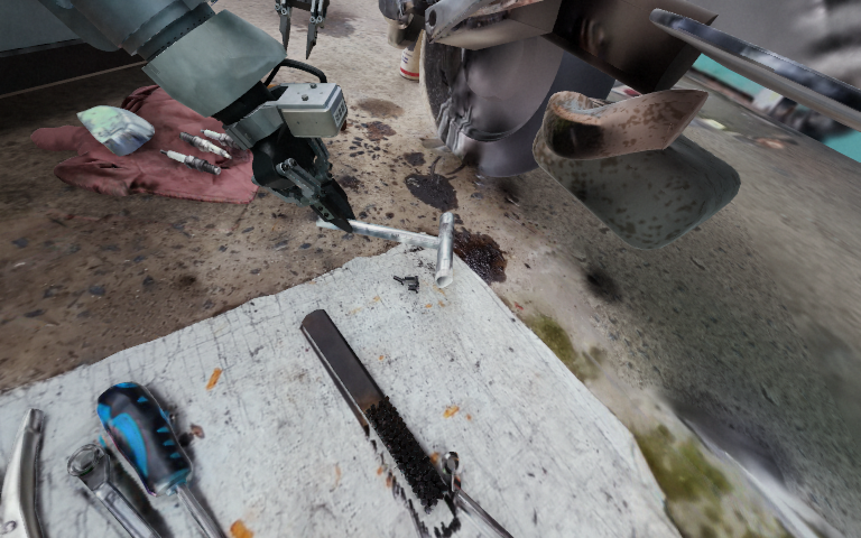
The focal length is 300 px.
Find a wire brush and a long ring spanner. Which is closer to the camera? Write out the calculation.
Wire brush: at (343, 355), depth ~ 34.2 cm
Long ring spanner: at (95, 475), depth ~ 24.2 cm
Comparison: 24.2 < 34.2
Closer to the camera: long ring spanner
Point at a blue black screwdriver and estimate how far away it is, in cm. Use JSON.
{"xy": [125, 417], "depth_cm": 25.4}
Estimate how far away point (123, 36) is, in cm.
19.5
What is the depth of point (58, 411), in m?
0.268
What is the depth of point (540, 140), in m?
0.412
